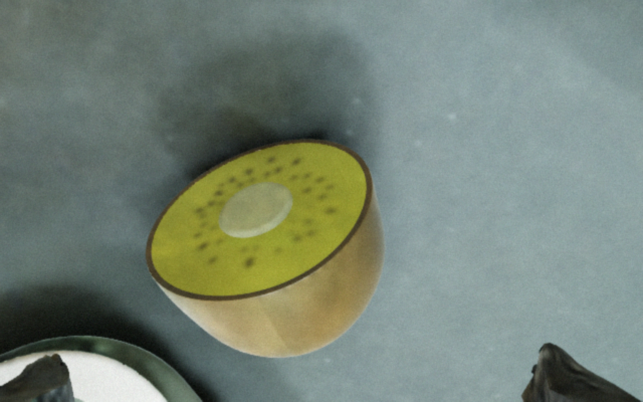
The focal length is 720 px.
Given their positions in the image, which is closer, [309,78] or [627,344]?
[309,78]

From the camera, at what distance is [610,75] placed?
0.146m

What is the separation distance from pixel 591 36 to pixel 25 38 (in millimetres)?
111

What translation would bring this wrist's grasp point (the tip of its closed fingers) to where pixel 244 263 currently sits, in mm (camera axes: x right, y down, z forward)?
(-11, -14, 15)

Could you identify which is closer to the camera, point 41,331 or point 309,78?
point 309,78

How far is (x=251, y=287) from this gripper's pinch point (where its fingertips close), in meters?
0.017

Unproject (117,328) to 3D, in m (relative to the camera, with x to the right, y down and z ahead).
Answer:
(-0.052, 0.033, 0.184)

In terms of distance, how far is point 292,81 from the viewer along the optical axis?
0.145 metres

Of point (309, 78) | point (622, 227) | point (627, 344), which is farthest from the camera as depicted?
point (627, 344)

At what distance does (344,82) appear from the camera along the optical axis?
0.146 m

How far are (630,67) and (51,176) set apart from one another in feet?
0.408

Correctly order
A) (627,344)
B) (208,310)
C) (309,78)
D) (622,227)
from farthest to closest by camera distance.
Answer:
(627,344), (622,227), (309,78), (208,310)

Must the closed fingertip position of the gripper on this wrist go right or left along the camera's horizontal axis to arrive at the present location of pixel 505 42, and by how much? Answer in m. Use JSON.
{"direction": "right", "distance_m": 0.039}

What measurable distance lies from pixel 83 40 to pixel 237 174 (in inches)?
1.56

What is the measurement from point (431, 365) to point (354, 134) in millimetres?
75

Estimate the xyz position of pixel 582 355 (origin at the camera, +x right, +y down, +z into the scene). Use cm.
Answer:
(7.0, 4.1, 19.2)

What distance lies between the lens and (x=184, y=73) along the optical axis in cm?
14.4

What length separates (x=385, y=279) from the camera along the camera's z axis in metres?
0.176

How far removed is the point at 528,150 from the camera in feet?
0.510

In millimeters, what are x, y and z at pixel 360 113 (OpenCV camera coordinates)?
(8, -18, 150)

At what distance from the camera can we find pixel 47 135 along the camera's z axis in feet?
0.497

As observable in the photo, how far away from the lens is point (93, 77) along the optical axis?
0.473ft

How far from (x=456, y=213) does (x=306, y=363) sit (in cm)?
6.0

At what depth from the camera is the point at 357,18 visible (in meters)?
0.138

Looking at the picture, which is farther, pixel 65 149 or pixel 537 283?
pixel 537 283

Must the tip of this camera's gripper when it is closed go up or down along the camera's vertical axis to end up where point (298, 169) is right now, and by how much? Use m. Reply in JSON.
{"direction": "up", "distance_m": 0.032}
